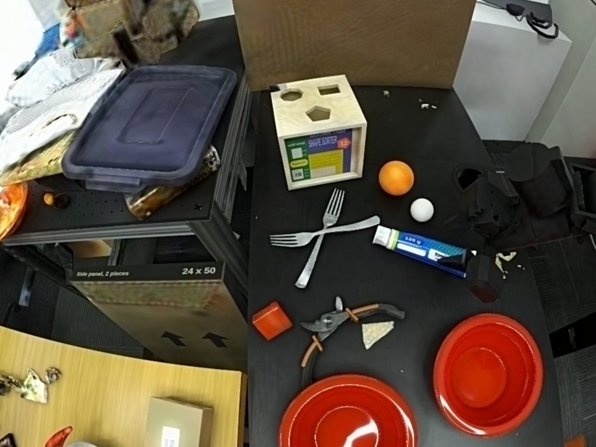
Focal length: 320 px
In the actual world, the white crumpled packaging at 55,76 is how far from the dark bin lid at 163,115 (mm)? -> About 261 mm.
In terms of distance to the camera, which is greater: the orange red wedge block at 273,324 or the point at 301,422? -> The orange red wedge block at 273,324.
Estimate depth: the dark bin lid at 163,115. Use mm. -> About 552 mm.
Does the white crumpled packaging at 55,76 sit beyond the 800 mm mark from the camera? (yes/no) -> No.
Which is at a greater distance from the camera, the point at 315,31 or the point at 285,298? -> The point at 315,31.
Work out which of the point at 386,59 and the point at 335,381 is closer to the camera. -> The point at 335,381.
